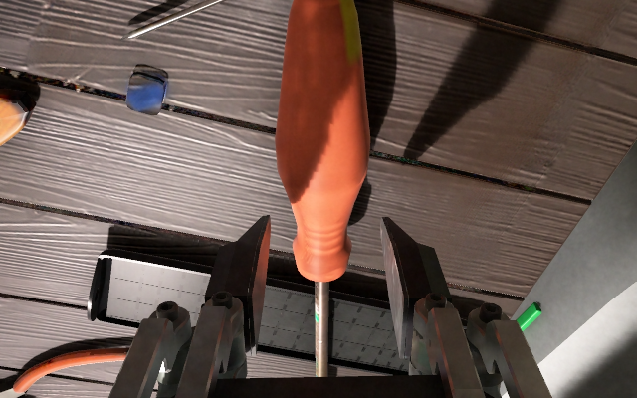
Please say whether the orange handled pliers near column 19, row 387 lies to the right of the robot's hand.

No.

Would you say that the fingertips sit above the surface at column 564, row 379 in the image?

Yes.

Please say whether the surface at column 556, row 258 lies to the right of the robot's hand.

Yes.

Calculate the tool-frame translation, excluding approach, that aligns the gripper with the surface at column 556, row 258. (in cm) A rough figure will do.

Right: 18 centimeters / down: 13 centimeters.

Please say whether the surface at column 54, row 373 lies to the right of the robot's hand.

No.

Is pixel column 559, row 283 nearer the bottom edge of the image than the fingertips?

Yes.

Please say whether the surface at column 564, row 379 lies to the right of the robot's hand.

Yes.

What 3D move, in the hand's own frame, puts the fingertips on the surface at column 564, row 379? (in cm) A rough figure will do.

Right: 18 centimeters / down: 21 centimeters / forward: 14 centimeters.

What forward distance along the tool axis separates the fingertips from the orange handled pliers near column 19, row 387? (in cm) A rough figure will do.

3 centimeters.

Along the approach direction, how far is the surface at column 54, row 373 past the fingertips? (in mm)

42 millimeters.

